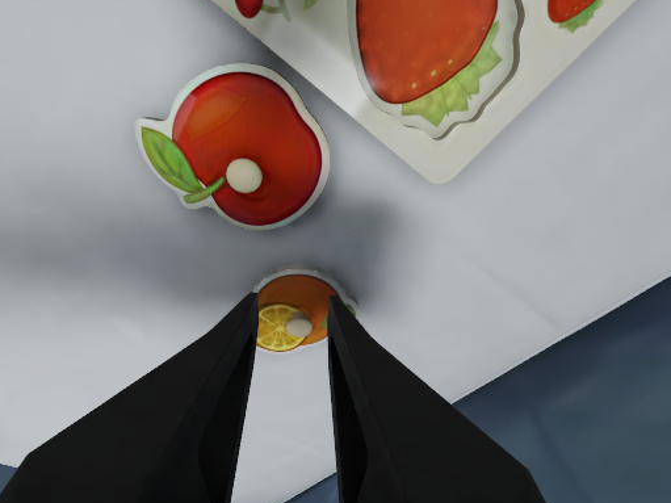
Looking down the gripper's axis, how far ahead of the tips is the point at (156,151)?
Looks like 30mm.
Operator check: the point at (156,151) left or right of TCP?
Left, as far as I can tell.
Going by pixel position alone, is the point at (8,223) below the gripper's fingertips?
No.
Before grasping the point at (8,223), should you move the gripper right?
No
